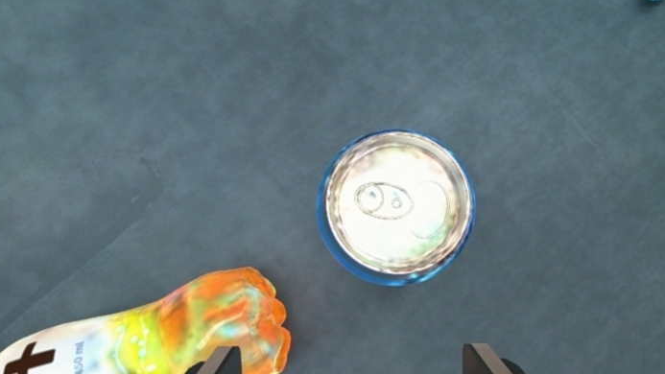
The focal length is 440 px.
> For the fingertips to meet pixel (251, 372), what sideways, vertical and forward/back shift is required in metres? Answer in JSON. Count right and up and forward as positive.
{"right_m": -0.05, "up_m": -0.03, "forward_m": 0.07}
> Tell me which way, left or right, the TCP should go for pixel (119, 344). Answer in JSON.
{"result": "left"}
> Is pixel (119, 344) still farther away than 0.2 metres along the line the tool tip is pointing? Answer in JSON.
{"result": false}
